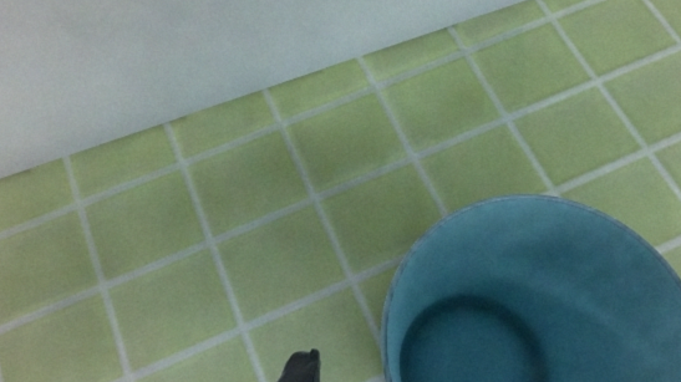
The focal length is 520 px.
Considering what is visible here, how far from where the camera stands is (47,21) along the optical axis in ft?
0.560

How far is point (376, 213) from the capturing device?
0.223 metres

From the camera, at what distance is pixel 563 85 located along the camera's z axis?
9.66 inches

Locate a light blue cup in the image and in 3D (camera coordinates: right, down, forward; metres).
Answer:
[518, 316], at (0.067, 0.048, 0.198)

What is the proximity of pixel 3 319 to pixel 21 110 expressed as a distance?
84mm

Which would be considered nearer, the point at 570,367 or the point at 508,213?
the point at 508,213

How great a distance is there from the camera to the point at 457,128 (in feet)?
0.779

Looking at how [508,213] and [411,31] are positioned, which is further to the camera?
[411,31]

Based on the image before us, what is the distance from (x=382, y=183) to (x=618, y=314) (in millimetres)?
106

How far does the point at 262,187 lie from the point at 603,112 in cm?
15.6

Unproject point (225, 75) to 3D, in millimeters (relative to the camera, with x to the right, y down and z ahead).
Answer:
(-50, -50, 228)

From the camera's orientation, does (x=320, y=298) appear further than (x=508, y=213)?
Yes

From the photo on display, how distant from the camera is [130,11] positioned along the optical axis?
0.180 metres

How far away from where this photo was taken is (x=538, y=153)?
23.2cm

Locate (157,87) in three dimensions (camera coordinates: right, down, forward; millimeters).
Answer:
(-76, -43, 218)

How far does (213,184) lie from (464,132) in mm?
114

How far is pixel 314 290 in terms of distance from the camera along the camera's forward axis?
21.0 centimetres

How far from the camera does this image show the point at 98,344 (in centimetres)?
20.3
